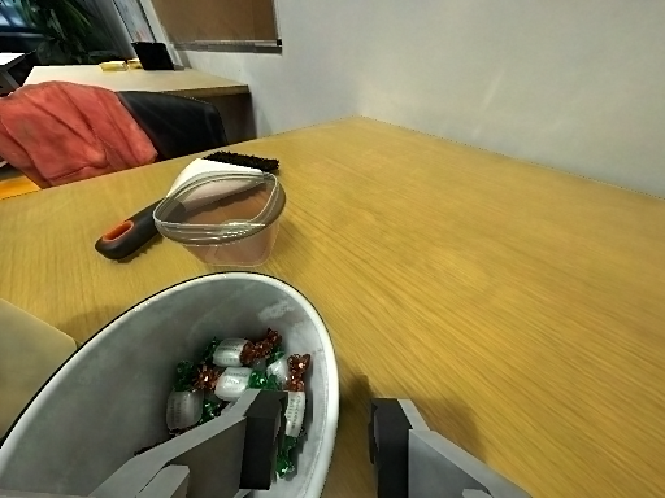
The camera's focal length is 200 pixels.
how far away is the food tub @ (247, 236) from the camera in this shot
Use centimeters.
about 17.8 cm
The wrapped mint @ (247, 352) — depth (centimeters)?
about 14.0 cm
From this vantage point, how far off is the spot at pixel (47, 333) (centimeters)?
about 12.6 cm
